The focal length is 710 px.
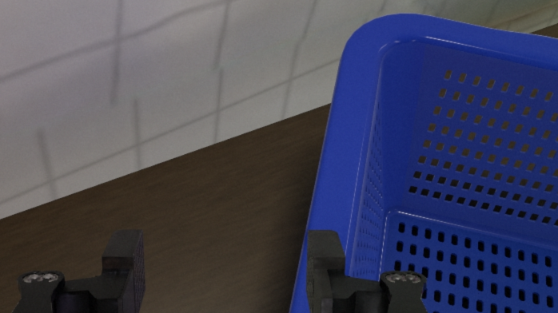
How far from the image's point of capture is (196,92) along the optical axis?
45.1 cm

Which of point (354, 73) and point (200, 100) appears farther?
point (200, 100)

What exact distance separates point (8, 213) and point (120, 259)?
0.287m

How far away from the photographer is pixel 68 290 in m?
0.160

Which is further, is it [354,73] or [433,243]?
[433,243]

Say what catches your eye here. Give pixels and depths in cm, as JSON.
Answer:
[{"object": "blue plastic basket", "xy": [409, 77], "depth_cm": 35.1}]

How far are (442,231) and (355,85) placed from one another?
0.404 ft

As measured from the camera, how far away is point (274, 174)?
1.368 ft

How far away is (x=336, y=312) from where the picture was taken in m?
0.161

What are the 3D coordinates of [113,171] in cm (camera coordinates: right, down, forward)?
(-10.8, 1.0, 46.2)

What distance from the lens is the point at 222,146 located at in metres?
0.425

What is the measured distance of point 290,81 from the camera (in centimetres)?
50.8

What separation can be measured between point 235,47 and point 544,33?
9.12 inches

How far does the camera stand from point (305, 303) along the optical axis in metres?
0.248

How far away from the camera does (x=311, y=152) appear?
1.412ft

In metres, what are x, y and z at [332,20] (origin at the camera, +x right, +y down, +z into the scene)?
(0.036, -0.091, 0.483)

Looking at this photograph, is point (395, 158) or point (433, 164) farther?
point (433, 164)

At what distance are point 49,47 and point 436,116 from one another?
197mm
